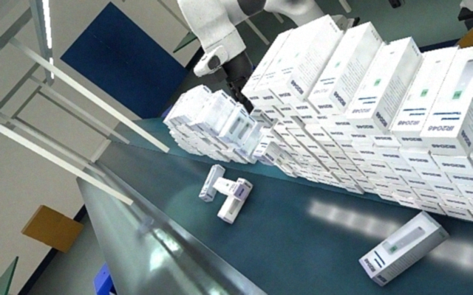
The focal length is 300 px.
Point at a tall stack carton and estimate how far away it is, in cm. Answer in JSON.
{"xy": [379, 82], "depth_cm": 48.7}
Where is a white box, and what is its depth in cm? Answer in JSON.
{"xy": [228, 188], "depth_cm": 110.9}
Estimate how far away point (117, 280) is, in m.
1.530
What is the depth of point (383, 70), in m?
0.498
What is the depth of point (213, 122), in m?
1.177
